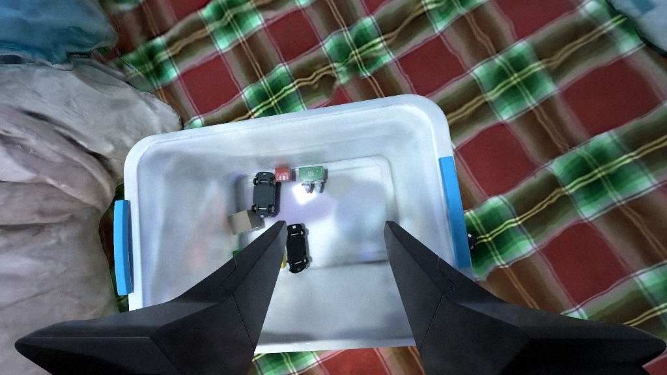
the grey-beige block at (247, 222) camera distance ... 24.5 cm.
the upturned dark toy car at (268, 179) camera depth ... 25.7 cm.
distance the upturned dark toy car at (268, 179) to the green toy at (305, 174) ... 5.0 cm.
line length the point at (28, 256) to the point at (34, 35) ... 22.4 cm.
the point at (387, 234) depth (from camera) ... 10.5 cm.
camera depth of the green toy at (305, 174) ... 25.2 cm.
